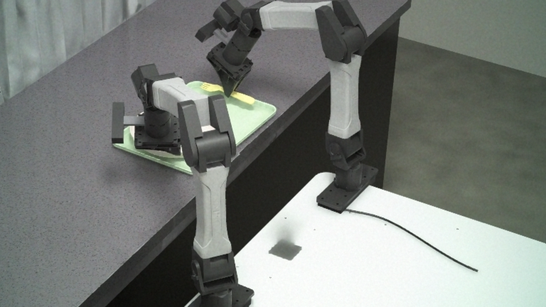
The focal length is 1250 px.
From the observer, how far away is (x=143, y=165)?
2.91 m

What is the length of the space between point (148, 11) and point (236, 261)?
3.560ft

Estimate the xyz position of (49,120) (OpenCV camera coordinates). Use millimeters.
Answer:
(-547, -81, 3062)

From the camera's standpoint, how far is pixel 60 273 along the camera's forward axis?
2553mm

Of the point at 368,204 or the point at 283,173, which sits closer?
the point at 368,204

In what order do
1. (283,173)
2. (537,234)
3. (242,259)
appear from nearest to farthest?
(242,259) < (283,173) < (537,234)

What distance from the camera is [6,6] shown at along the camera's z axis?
3.06m

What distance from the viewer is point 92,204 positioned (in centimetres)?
276.5

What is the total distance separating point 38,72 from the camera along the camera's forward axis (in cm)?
324.5

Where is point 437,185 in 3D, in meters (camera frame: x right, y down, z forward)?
(0.581, 0.112, 4.414)

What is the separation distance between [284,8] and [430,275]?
27.33 inches

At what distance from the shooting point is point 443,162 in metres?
4.54

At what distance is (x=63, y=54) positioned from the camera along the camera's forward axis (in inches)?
131.15

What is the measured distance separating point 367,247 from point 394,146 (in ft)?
5.99

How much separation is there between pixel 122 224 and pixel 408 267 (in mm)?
636

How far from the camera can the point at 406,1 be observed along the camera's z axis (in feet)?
12.21

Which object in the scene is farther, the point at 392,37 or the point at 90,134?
the point at 392,37

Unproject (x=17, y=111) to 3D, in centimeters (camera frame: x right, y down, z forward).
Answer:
(-63.1, -10.3, 309.0)

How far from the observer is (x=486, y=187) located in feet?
14.47

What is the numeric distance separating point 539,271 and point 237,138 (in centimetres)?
77.9

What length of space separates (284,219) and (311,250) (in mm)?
133

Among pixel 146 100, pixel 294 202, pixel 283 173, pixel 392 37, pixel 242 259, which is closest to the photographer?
pixel 146 100

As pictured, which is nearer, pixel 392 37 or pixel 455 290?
pixel 455 290
